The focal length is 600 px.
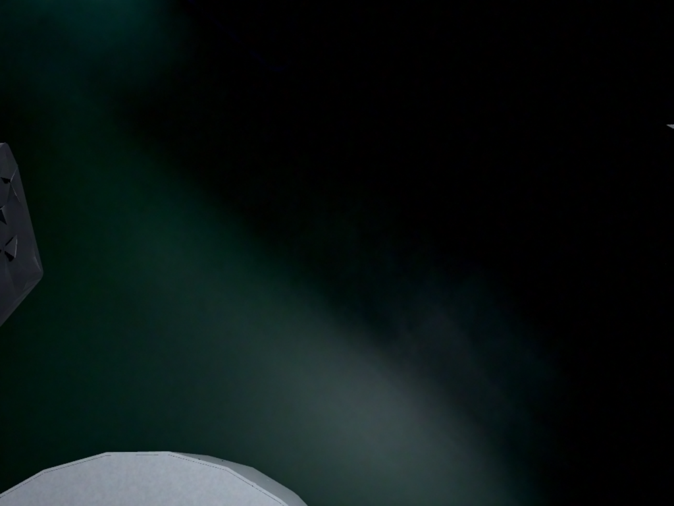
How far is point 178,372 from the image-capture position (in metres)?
0.928

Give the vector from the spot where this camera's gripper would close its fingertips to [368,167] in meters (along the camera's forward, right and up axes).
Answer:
(0.959, 0.055, 0.142)

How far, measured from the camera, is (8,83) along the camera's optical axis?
43.30 inches

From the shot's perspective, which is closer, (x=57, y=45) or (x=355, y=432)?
(x=355, y=432)

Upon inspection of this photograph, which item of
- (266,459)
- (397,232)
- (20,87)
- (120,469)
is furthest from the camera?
(20,87)

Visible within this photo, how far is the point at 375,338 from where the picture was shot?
950 mm

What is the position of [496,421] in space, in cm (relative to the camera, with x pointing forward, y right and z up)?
(91.0, 24.1, -25.5)

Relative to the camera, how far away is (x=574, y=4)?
1.177 m

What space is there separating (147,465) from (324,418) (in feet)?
1.108

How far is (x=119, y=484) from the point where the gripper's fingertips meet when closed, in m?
0.618

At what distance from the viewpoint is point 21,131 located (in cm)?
106.7

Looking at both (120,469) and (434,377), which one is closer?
(120,469)

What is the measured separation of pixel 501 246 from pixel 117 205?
2.138 feet

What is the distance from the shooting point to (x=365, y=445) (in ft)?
2.939

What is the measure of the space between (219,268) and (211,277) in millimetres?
19

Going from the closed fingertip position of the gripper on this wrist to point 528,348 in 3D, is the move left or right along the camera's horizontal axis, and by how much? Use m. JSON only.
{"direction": "right", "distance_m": 0.301}

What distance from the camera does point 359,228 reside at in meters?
1.013

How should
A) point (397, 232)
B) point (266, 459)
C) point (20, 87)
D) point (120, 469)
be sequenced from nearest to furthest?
1. point (120, 469)
2. point (266, 459)
3. point (397, 232)
4. point (20, 87)

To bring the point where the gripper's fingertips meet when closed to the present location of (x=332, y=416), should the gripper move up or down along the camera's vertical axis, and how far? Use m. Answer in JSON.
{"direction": "down", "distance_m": 0.255}

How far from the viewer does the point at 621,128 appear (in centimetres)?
108.4

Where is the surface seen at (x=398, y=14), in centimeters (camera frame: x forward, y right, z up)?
(116.3, 11.9, 46.0)

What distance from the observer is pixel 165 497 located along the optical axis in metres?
0.612

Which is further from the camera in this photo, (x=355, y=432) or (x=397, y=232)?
(x=397, y=232)

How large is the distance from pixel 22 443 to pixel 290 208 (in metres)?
0.543

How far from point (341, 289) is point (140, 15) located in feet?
2.187

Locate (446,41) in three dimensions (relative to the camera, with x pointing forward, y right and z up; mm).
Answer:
(1143, 208, 401)

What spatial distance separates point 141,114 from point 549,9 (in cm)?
80.3
